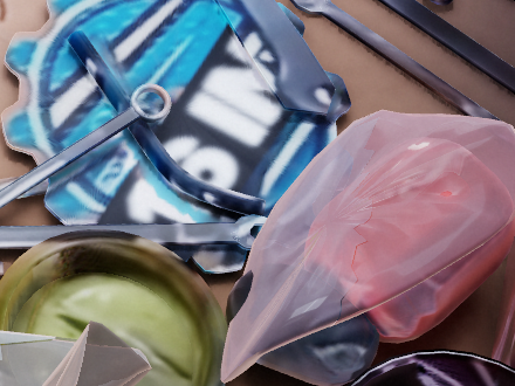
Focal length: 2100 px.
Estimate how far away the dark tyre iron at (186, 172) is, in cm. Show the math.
Actual size ≈ 8.2 cm
Endpoints: (133, 137), (251, 214)
Size in the image = √((251 - 133)² + (214 - 137)²) = 141 px
Distance = focal length · actual size / size in the image = 2100 · 8.2 / 141 = 122.1 cm
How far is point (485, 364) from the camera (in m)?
1.135
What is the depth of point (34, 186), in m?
1.196
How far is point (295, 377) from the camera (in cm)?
116.3
